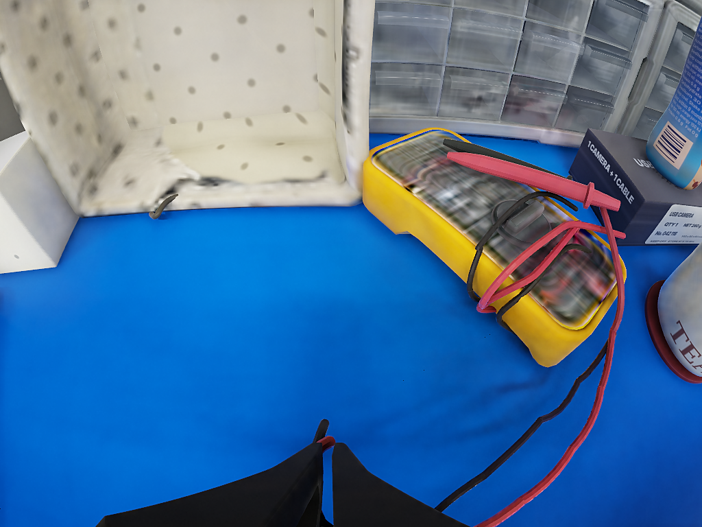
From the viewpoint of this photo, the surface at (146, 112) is 252 mm away.
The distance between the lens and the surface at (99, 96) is 227 mm.
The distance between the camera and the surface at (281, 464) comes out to 67 mm.
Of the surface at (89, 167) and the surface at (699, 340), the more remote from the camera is the surface at (89, 167).
